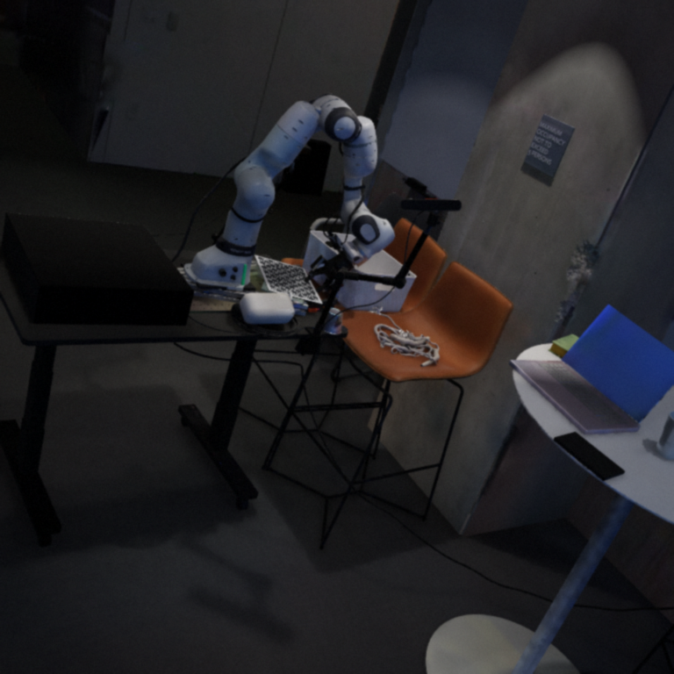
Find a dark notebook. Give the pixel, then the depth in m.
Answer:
(583, 452), 1.785 m

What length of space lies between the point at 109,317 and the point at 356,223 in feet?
2.92

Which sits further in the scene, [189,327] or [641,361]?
[189,327]

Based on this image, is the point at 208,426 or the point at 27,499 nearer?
the point at 27,499

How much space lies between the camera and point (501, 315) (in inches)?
107.74

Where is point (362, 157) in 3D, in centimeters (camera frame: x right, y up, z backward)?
(8.2, 57.2, -247.3)

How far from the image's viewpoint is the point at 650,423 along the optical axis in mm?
2067

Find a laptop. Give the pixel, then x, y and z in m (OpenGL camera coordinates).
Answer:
(596, 382), at (0.711, -0.124, -2.128)

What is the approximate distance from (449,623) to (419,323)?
1.08m

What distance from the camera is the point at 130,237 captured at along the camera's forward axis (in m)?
2.48

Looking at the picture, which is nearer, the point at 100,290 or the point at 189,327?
the point at 100,290

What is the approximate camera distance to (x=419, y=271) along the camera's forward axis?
312.3cm

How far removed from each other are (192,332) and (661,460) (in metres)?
1.32

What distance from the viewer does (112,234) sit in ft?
8.06

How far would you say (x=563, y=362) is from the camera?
2216mm

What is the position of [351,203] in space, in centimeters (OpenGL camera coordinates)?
(5.0, 46.4, -269.0)

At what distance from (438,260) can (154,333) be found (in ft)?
4.13

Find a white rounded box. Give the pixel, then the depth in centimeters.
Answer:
[281, 310], 243.4 centimeters

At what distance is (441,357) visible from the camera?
2839mm

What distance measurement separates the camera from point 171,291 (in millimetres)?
2237
